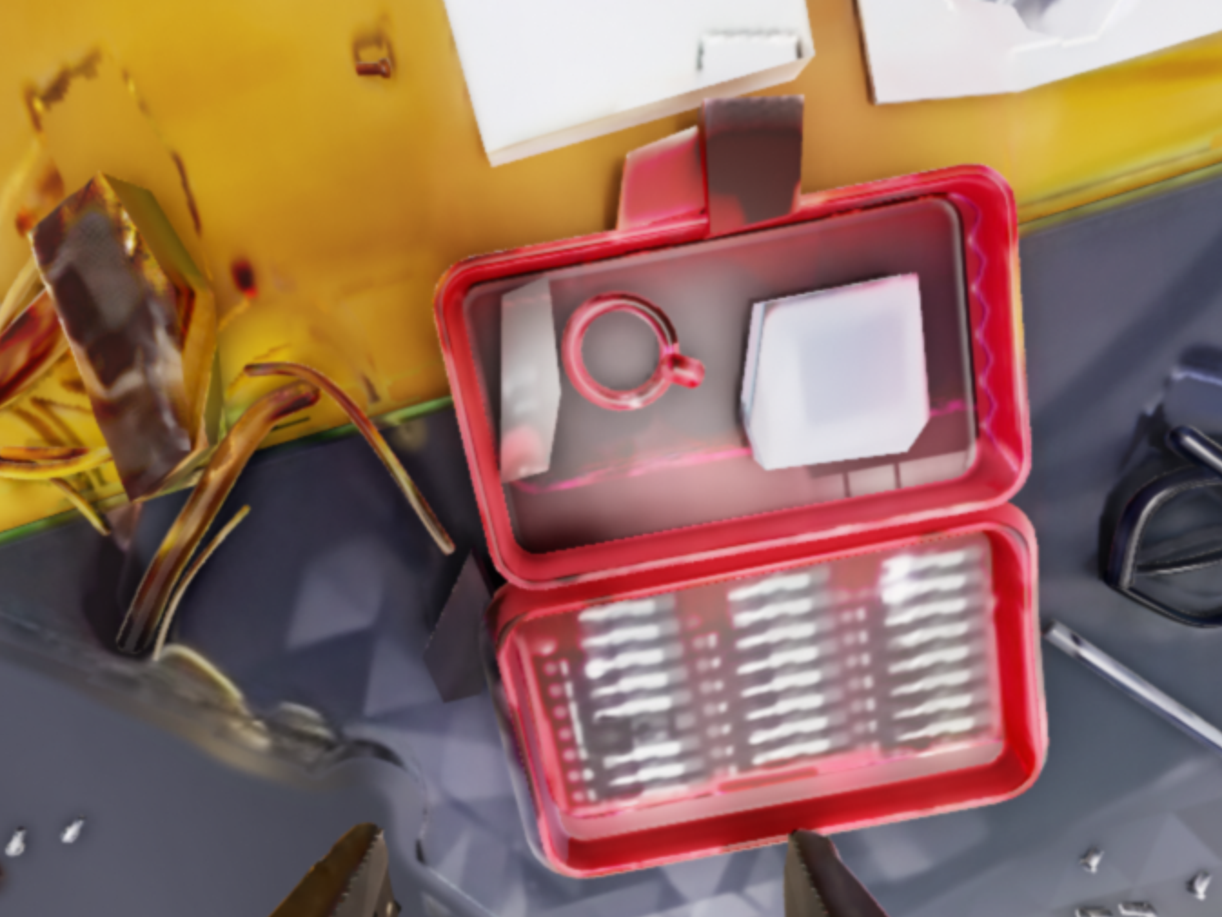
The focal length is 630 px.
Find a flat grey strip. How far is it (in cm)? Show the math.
Pixel: (532, 340)
Edge pixels: (531, 283), (531, 475)
Apparent size = 475 − 283 = 192 px
Actual size ≈ 5.6 cm
Depth = focal length × actual size ÷ apparent size = 630 × 5.6 ÷ 192 = 18.4 cm
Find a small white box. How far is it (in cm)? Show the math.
Pixel: (861, 405)
Edge pixels: (743, 384), (925, 360)
Apparent size = √((925 − 743)² + (384 − 360)²) = 184 px
Actual size ≈ 5.1 cm
Depth = focal length × actual size ÷ apparent size = 630 × 5.1 ÷ 184 = 17.5 cm
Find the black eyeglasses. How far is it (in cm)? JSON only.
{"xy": [1135, 512], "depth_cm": 19.9}
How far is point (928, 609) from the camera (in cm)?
20.4
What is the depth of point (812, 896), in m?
0.07
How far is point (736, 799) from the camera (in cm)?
21.6
